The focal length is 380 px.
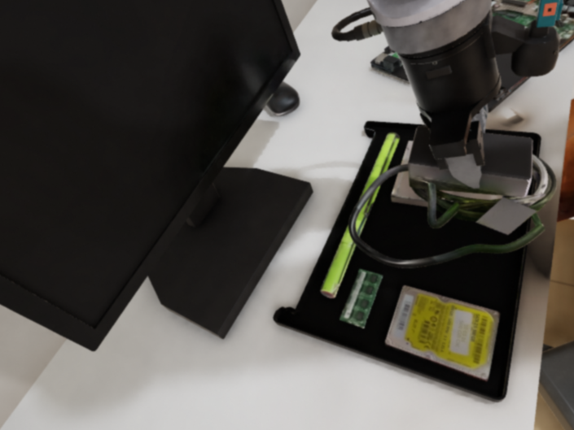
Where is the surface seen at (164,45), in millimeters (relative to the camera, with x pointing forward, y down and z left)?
(354, -157, 113)

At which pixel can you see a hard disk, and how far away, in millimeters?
(418, 334), 389 millimeters

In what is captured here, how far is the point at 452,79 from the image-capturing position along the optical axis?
29.4 cm

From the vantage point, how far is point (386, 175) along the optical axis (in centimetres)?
42.2

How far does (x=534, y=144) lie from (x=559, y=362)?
64.9 cm

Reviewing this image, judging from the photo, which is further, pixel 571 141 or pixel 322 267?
pixel 571 141

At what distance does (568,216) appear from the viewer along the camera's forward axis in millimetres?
525

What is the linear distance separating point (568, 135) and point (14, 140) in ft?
2.37

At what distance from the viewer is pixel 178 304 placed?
47.6 cm

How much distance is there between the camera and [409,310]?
1.331ft

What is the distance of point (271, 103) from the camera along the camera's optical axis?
0.68 meters

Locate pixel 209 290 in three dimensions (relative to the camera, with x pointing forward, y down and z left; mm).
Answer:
(477, 94, 96)

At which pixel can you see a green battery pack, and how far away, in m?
(328, 292), 0.432 m

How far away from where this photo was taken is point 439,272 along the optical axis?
0.43m

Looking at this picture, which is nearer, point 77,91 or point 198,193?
point 77,91

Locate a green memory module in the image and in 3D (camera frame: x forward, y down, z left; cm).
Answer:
(357, 297), at (43.5, 9.4, -7.9)

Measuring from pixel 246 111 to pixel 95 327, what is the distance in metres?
0.28

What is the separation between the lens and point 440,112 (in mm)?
321

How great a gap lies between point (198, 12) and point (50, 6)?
5.74 inches

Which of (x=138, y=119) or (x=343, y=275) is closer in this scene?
(x=138, y=119)
